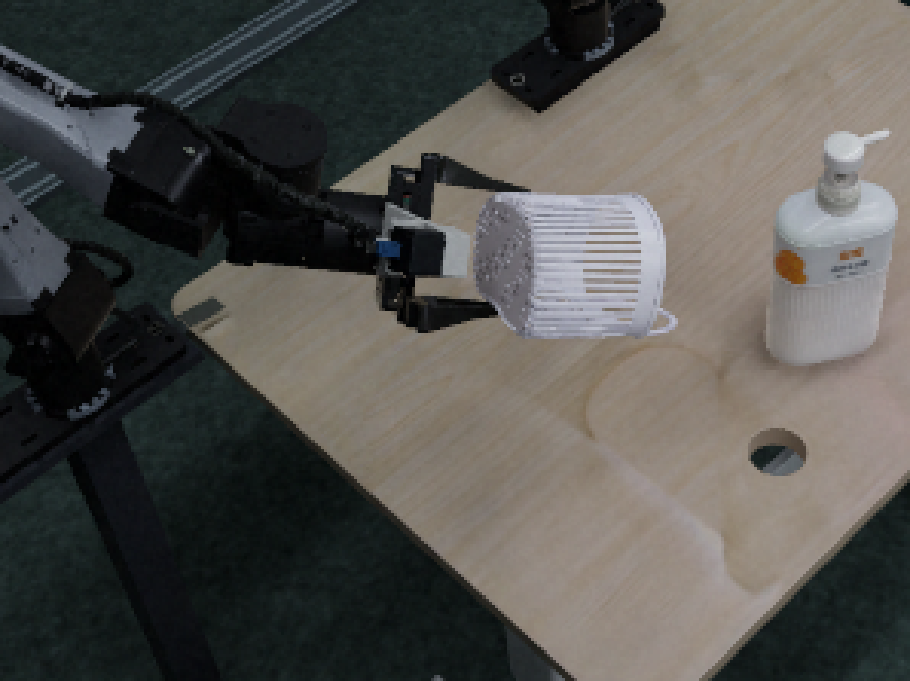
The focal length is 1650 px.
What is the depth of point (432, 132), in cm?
165.7
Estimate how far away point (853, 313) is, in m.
1.394
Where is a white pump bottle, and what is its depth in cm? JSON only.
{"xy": [847, 276], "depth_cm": 135.5}
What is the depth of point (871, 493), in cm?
134.6
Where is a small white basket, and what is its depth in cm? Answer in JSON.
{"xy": [514, 245], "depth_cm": 114.2}
